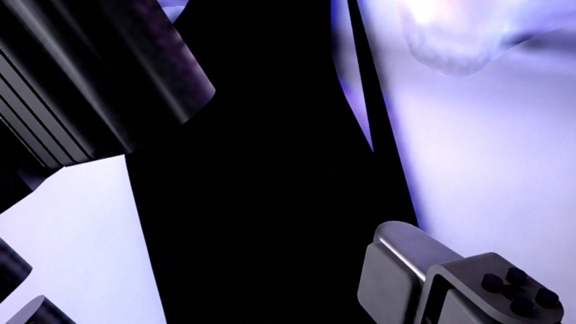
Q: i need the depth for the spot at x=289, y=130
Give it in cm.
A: around 17.5 centimetres
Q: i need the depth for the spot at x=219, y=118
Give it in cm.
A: around 18.1 centimetres
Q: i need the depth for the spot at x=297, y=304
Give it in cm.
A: around 18.3 centimetres
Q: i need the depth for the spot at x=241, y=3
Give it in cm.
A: around 17.3 centimetres
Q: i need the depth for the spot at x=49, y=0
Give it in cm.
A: around 4.1 centimetres
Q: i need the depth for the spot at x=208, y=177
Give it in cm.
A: around 18.5 centimetres
